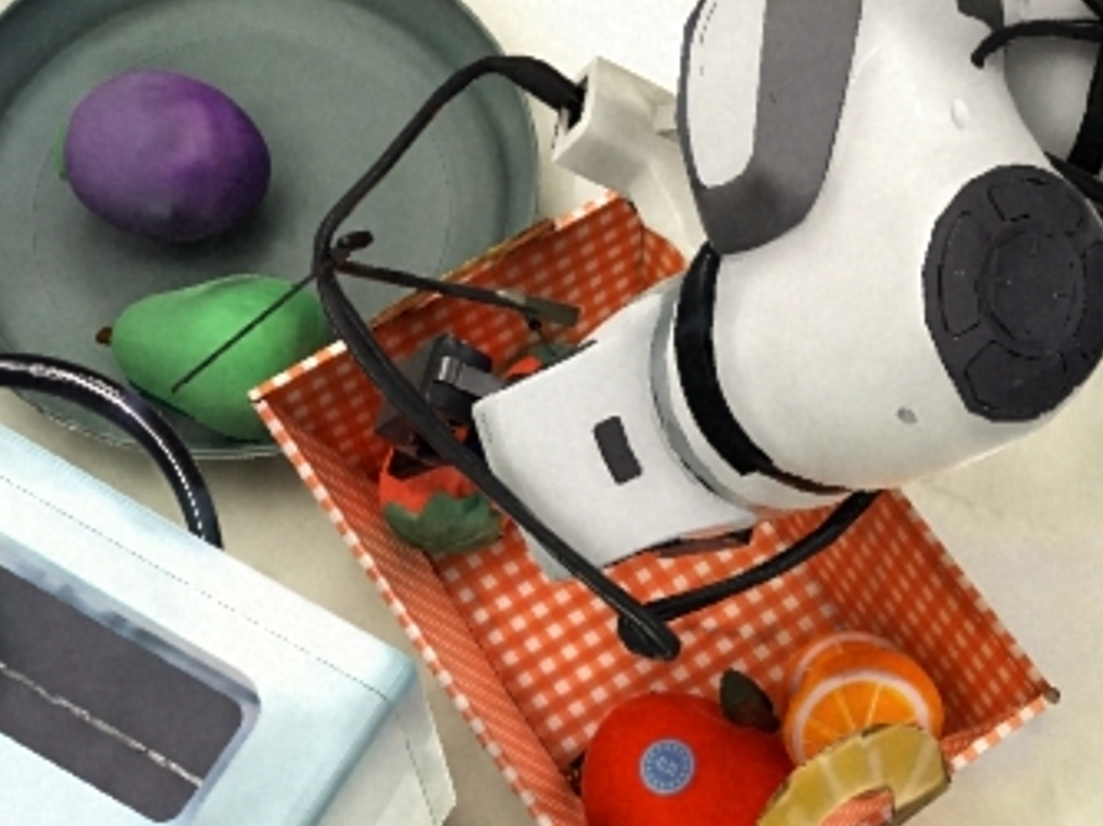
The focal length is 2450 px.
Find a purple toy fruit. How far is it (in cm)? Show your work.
Pixel: (213, 150)
Edge pixels: (95, 89), (230, 224)
Apparent size = √((230 − 95)² + (224 − 89)²) = 191 px
Physical size ≈ 7.4 cm
Depth = focal length × physical size / apparent size = 2450 × 7.4 / 191 = 94.9 cm
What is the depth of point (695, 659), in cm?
97.5
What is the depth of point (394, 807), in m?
0.831
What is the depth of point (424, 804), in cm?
87.0
